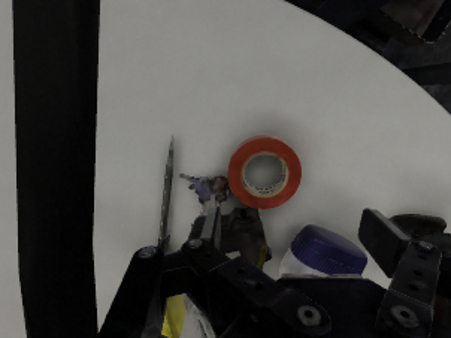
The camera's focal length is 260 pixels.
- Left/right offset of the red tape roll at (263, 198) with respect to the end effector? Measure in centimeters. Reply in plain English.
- The TCP must translate sideways to align with the red tape roll at (263, 198), by 1.0 centimeters left.
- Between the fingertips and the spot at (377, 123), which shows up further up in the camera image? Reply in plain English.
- The spot at (377, 123) is further up in the camera image.
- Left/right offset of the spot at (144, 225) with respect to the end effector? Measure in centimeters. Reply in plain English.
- The TCP must translate sideways to align with the spot at (144, 225), by 13.0 centimeters left.
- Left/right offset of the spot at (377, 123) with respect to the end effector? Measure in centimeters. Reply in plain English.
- The TCP must translate sideways to align with the spot at (377, 123), by 9.3 centimeters right.
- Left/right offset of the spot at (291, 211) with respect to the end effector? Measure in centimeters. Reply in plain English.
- The TCP must translate sideways to align with the spot at (291, 211), by 2.1 centimeters right.
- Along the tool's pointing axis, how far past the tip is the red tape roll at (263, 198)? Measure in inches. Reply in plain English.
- The axial distance from the jaws to the red tape roll at (263, 198) is 2.5 inches.
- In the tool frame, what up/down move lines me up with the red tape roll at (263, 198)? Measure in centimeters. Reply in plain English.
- The TCP, moving up or down in the end effector's frame to center on the red tape roll at (263, 198), needs to go 1.8 centimeters down.
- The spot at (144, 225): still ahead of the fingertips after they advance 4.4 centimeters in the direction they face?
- yes
